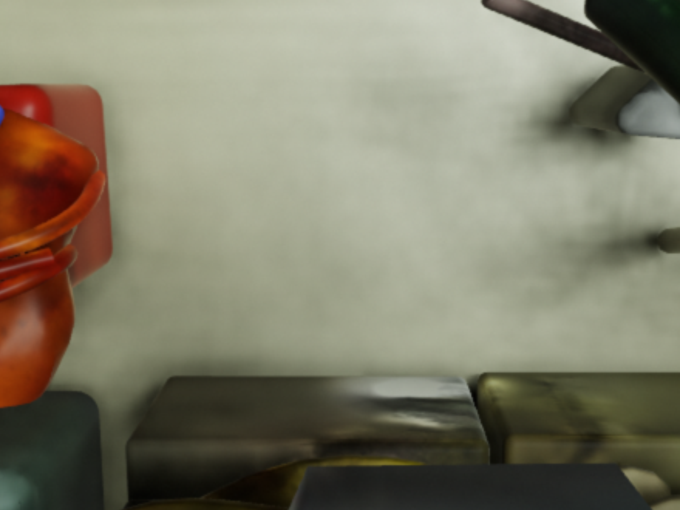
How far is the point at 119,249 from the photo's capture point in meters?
0.432

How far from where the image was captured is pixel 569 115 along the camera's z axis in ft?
1.365

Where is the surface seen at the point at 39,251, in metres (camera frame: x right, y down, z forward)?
(-0.089, -0.001, 0.311)

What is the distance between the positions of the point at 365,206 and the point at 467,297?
2.16 inches

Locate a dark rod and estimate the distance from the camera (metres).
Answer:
[668, 34], 0.237 metres

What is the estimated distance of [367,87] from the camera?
42.0 cm

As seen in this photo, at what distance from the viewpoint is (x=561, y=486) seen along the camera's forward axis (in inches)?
7.98

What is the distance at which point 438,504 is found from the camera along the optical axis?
19.4 centimetres

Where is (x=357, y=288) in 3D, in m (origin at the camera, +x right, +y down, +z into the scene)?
(0.007, 0.013, 0.432)

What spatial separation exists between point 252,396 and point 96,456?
0.074m

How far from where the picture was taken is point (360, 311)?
43.4 centimetres

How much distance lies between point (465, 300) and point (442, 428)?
0.079 metres

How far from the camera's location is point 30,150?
0.326 metres

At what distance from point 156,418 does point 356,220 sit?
0.113 metres

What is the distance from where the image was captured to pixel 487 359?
436 millimetres
